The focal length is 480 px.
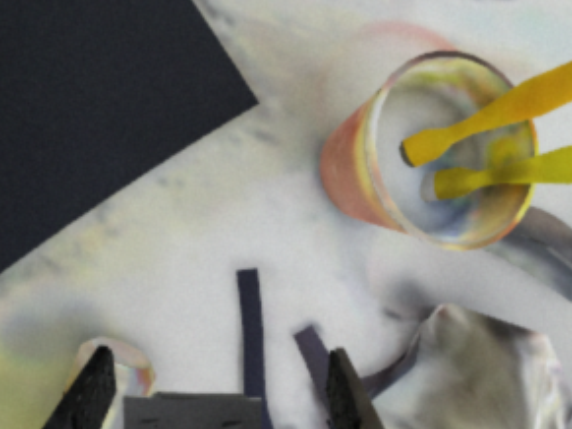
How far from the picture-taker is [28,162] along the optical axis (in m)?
0.345

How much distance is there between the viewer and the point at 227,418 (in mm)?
85

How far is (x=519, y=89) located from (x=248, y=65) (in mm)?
211

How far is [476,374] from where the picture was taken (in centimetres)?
34.7

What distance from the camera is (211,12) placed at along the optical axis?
0.369 meters

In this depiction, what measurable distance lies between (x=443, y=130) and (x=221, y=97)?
17.4 cm

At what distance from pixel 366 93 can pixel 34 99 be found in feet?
0.900

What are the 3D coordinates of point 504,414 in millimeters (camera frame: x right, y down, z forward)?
(168, 148, 317)

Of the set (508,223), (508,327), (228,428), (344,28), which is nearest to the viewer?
(228,428)

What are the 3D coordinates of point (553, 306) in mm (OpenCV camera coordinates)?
(270, 88, 426)

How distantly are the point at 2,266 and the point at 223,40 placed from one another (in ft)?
0.850

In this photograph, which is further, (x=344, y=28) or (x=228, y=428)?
(x=344, y=28)

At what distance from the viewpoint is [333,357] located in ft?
0.629

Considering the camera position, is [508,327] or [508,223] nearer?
[508,223]

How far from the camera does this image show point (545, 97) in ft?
0.801

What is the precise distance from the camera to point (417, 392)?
1.172ft

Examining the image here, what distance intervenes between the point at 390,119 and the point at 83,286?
264 mm

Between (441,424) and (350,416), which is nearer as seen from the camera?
(350,416)

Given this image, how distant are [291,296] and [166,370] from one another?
12.0 centimetres

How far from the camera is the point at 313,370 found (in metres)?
0.385

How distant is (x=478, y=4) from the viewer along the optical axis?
40.8 cm

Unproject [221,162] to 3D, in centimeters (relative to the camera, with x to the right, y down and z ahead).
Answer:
(-5.1, -4.1, 37.2)

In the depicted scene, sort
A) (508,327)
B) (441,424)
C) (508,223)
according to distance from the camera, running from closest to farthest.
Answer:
1. (508,223)
2. (441,424)
3. (508,327)
